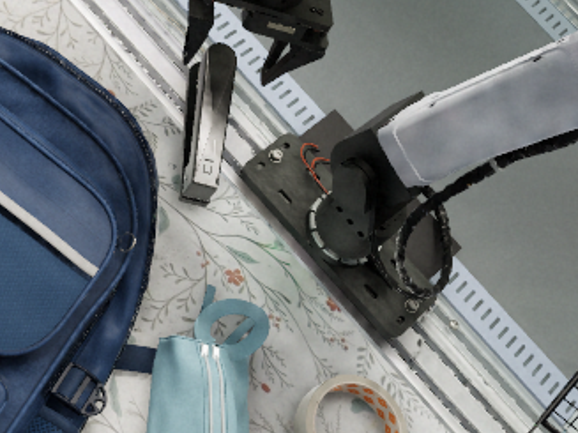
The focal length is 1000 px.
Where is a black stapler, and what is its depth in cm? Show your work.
Location: (198, 119)
Endpoints: (191, 204), (216, 42)
Span in pixels = √((216 - 191)² + (204 - 42)²) = 164 px
Real span ≈ 14.6 cm
Distance from the camera = focal length · real span / span in pixels = 1000 · 14.6 / 164 = 89.0 cm
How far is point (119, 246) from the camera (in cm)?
77.4
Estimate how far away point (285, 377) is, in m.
0.82
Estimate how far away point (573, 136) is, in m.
0.65
